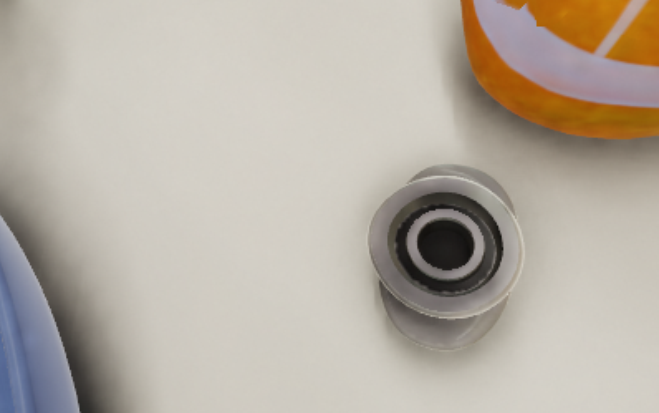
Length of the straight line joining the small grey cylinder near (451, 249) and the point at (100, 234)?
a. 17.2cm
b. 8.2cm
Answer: b
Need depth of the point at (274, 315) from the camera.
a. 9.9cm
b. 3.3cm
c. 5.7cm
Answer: a
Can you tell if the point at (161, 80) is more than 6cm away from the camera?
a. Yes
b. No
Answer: a
